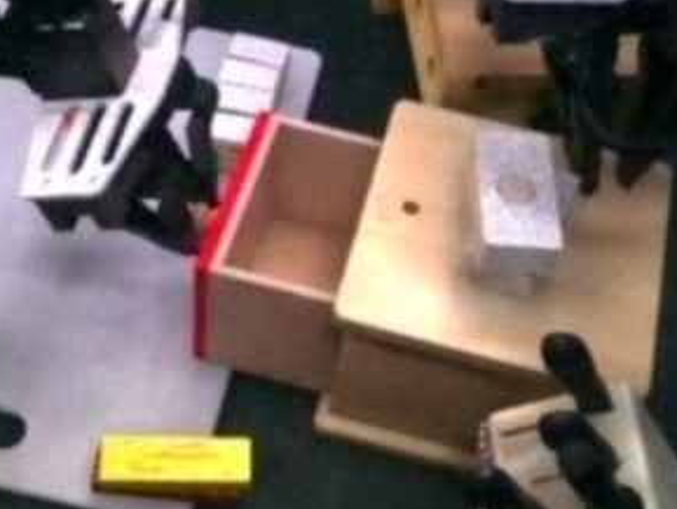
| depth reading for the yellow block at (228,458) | 58.5 cm |
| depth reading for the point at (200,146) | 61.8 cm |
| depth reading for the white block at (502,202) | 54.4 cm |
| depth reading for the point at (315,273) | 68.0 cm |
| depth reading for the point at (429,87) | 69.3 cm |
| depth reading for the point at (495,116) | 65.7 cm |
